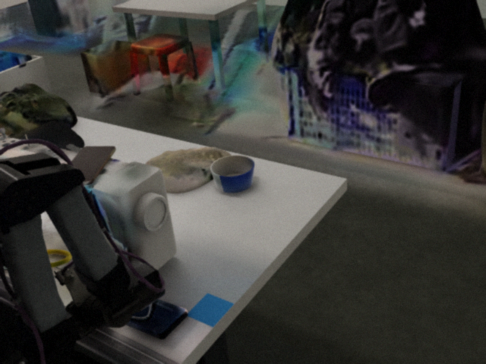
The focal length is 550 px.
Which is the more faraway one, the handwheel @ (151, 205) or the round tub @ (241, 168)? Tell me briefly.

The round tub.

How far is the handwheel @ (151, 205) to the dark blue square case @ (161, 310)? Tell me briefly.

About 0.208 m apart.

To grasp the round tub @ (241, 168), what opening width is needed? Tell me briefly.

Looks like 0.110 m.

